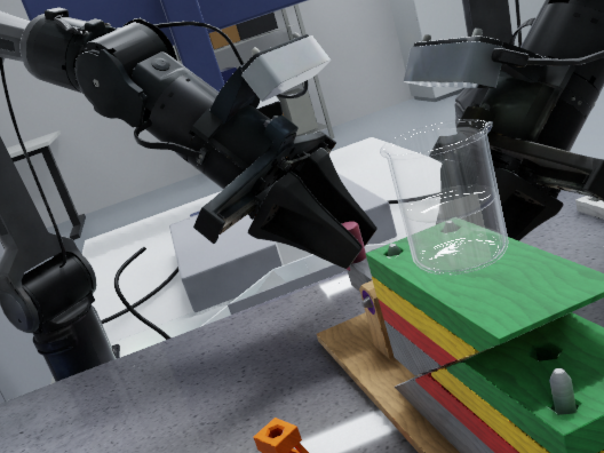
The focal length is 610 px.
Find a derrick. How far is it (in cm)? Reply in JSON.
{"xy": [281, 440], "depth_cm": 30.7}
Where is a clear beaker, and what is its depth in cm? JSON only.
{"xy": [469, 207], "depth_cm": 26.0}
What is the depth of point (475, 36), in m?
0.34
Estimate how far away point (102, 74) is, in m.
0.45
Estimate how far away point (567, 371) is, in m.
0.24
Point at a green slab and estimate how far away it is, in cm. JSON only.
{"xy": [483, 314], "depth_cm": 24.1}
